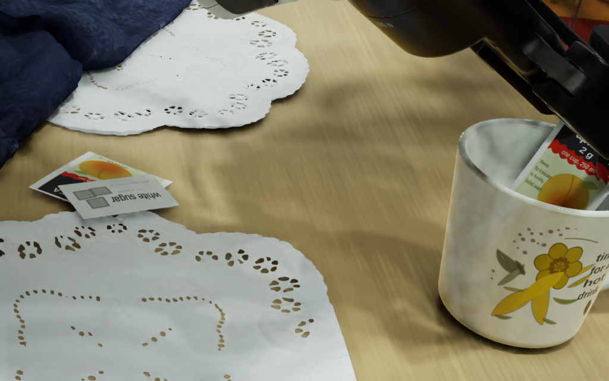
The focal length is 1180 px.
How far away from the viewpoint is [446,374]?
1.852ft

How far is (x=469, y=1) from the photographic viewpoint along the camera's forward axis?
46.6 cm

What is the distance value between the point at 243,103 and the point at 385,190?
12.3cm

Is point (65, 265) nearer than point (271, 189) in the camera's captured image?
Yes

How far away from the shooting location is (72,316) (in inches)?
21.66

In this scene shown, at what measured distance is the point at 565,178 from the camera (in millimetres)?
588

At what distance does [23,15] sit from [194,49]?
129mm

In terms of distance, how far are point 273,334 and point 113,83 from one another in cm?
27.3

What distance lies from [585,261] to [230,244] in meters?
0.184

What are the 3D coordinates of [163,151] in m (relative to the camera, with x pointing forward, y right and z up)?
(0.707, -0.084, 0.023)

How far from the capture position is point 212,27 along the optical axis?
2.887 feet

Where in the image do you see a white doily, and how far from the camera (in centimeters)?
(259, 330), 56.8 centimeters

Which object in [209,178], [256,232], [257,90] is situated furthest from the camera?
[257,90]

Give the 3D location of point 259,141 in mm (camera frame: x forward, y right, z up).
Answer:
(740, -28, 31)

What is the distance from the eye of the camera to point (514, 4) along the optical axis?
0.475 metres

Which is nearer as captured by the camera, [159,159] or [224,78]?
[159,159]

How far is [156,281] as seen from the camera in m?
0.586

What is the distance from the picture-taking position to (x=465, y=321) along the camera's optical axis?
592mm

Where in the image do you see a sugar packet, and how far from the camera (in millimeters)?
(141, 191), 650 millimeters
